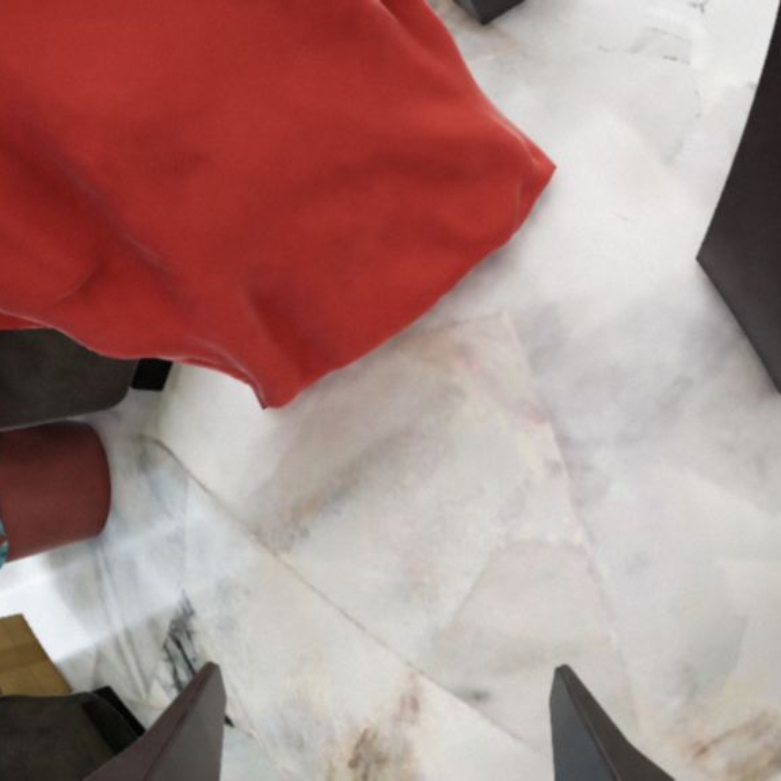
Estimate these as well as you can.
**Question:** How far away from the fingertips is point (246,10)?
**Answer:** Roughly 253mm

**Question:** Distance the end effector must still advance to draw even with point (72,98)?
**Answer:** Roughly 70mm

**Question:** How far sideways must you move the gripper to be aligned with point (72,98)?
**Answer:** 123mm to the left

